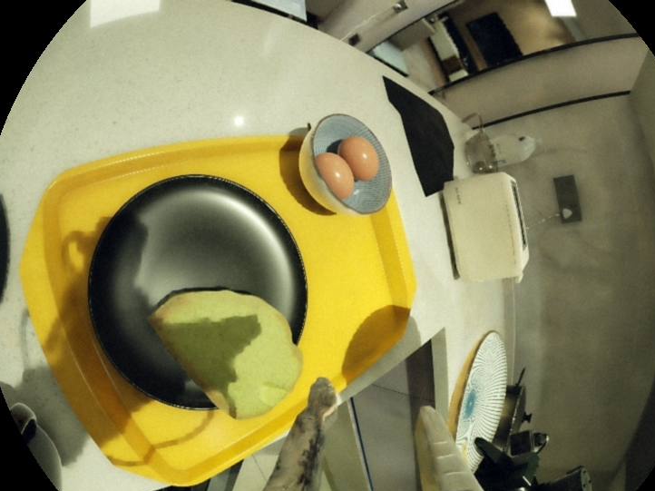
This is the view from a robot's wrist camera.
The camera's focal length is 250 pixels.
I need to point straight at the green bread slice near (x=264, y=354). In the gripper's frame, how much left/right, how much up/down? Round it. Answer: Go 8 cm to the left and 5 cm down.
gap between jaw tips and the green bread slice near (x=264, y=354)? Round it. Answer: Close to 13 cm.
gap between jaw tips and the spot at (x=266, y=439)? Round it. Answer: Close to 18 cm.
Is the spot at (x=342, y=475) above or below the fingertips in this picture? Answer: The spot at (x=342, y=475) appears below the fingertips in the picture.
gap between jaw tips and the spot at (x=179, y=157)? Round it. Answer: Close to 24 cm.
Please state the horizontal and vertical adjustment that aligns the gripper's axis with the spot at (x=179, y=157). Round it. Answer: To center the spot at (x=179, y=157) on the tool axis, the gripper moves 16 cm to the left and 12 cm up.
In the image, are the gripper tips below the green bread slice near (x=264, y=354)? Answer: Yes.
